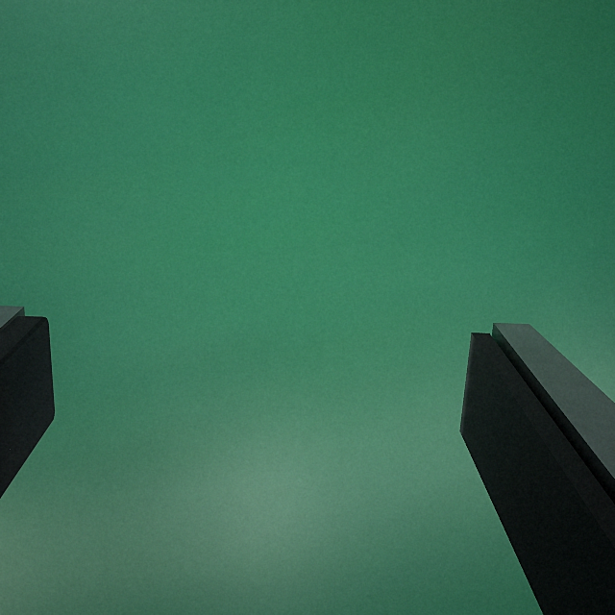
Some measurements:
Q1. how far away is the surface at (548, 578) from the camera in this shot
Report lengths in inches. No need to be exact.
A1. 2 in

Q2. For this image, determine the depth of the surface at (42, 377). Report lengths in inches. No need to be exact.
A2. 3 in

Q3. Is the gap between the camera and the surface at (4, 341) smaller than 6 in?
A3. Yes

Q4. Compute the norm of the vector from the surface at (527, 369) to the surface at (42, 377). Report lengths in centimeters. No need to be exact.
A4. 5 cm

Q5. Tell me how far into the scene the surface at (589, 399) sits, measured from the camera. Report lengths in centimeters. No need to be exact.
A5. 6 cm

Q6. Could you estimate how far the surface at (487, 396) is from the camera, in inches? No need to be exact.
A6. 3 in

